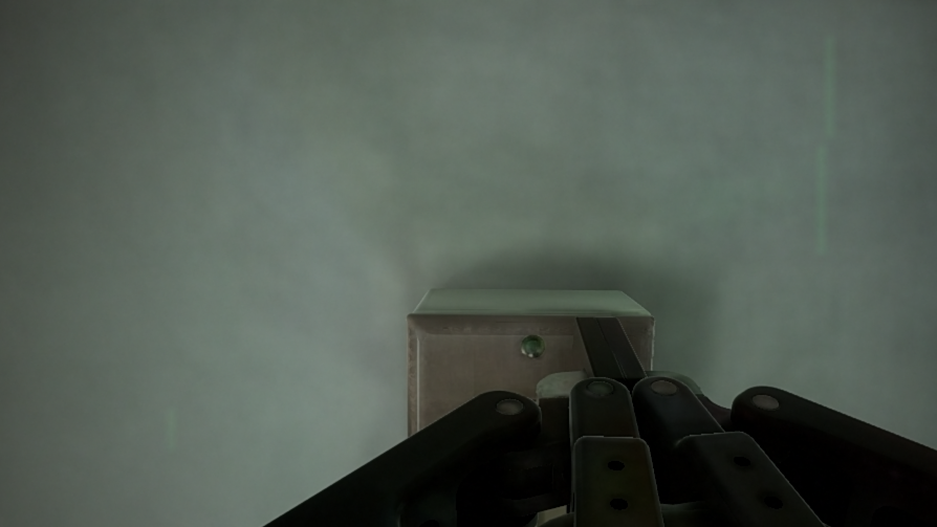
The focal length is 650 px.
Question: From the fingertips, how far forward (along the gripper axis) is the spot at pixel x=147, y=50 in m? Number only.
Answer: 0.080

Question: Homework: in the wrist camera image, how far above or below the gripper axis is the spot at pixel x=147, y=50 in m? Number only. Count down as positive.
Answer: -0.073

Question: Which way must you shift to be aligned with the spot at pixel x=147, y=50: left or right?
Answer: left

Question: To get the tool pointing straight at the spot at pixel x=595, y=1, which way do I go and by how much in m? Number only. Use signs: + is right and down.
Answer: (0.010, -0.088)

Question: Would the gripper have to move left or right to meet the spot at pixel x=170, y=75?
Answer: left

Question: How far must I push the gripper forward so the fingertips line up with the spot at pixel x=595, y=1 in m? Number only.
Answer: 0.078

